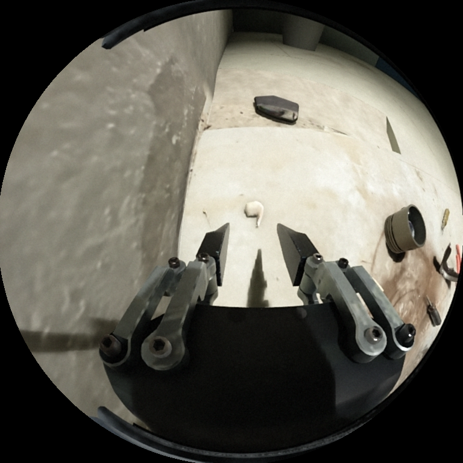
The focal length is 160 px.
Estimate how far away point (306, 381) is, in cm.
2.3
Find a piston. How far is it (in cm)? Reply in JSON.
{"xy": [395, 239], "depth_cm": 13.9}
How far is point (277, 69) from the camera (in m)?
0.303
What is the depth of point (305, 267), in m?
0.068
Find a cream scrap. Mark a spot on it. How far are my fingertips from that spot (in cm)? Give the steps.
Where the fingertips would meet: pixel (253, 226), depth ≈ 13.3 cm
Cream scrap: pixel (250, 208), depth ≈ 17.8 cm
Ahead = object depth - fingertip depth = 17.8 - 13.3 = 4.5 cm
Right of the fingertips ≈ 0.3 cm
Down from the fingertips ≈ -2.1 cm
Distance = √(ahead² + right² + down²) = √(4.5² + 0.3² + (-2.1)²) = 5.0 cm
